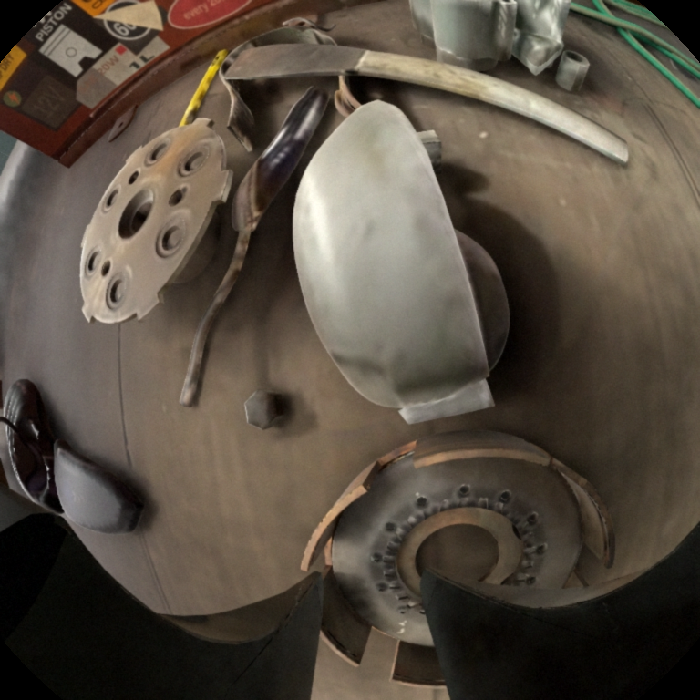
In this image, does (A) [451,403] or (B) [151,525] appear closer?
(A) [451,403]

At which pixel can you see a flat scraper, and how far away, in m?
(431, 73), 0.109 m

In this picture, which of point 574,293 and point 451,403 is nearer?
point 451,403

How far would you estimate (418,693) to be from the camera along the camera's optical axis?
10.0cm

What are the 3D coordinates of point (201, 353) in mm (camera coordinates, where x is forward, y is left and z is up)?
(142, 73, -2)

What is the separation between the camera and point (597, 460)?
97 millimetres

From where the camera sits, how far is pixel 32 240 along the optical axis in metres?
0.249

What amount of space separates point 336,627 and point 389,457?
0.080 m

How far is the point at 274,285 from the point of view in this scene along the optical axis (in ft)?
0.452

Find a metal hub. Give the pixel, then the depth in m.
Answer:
[156,242], 0.106 m

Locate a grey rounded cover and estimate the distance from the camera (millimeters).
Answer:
(451, 321), 63 millimeters

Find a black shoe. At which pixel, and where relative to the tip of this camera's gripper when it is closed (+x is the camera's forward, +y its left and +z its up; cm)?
(53, 468), offset (6.9, 25.4, -2.1)

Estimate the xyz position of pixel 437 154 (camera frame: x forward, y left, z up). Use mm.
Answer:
(109, -36, 81)

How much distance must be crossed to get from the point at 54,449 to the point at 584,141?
407 mm

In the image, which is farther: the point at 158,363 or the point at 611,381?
the point at 158,363

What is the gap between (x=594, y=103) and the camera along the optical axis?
0.336 ft

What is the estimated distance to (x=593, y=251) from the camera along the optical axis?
0.104m

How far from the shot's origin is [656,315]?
0.093 metres

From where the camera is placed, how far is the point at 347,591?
10.9 centimetres

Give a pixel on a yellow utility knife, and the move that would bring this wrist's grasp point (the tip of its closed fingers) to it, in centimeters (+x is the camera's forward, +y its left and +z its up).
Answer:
(190, 111), offset (7.5, 12.9, 25.9)

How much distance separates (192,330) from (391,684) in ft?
0.771

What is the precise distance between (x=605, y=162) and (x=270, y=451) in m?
0.222
